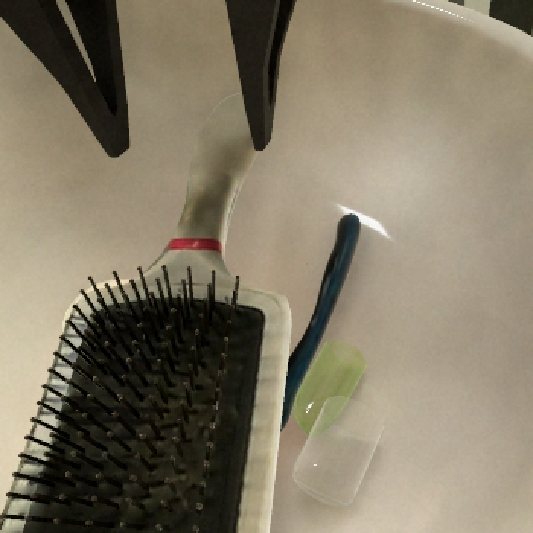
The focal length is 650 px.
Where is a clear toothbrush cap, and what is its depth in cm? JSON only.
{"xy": [337, 453], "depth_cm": 20.9}
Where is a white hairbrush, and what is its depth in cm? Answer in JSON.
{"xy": [177, 355], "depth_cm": 21.7}
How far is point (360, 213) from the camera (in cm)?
31.2
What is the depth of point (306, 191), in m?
0.327
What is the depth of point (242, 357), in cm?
22.1
